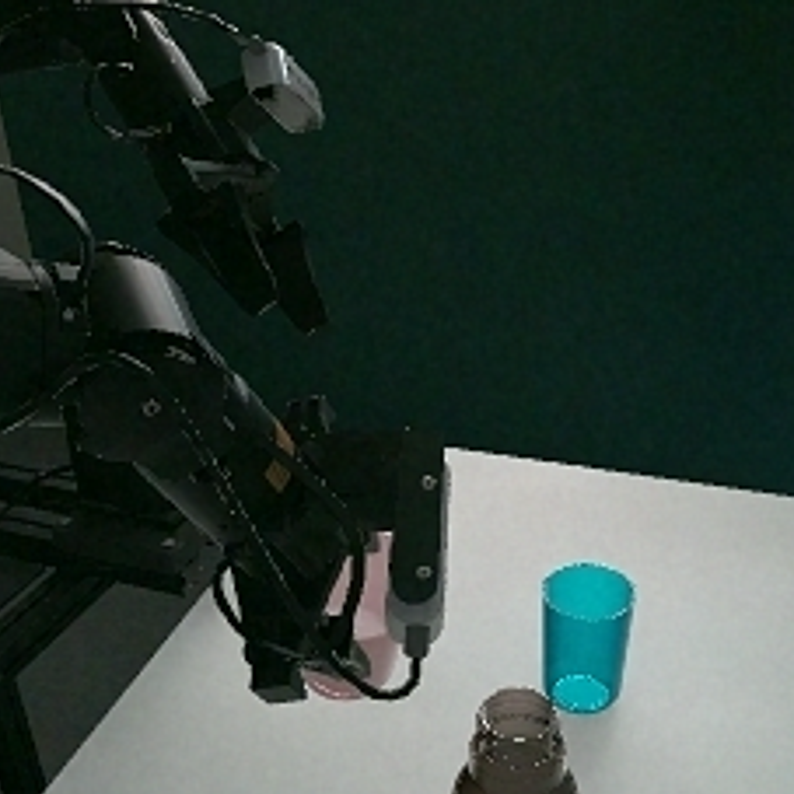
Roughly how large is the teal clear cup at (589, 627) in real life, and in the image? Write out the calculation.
True size ≈ 11.3 cm
Edges: (589, 564), (589, 712)
Apparent size = 712 - 564 = 148 px
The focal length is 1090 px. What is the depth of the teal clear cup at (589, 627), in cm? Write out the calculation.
Distance = focal length * true size / apparent size = 1090 * 11.3 / 148 = 83.2 cm
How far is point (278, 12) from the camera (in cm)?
209.6
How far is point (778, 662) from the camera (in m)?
0.902
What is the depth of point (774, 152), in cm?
197.1
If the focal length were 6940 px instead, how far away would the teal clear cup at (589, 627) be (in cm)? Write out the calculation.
Distance = focal length * true size / apparent size = 6940 * 11.3 / 148 = 529.9 cm
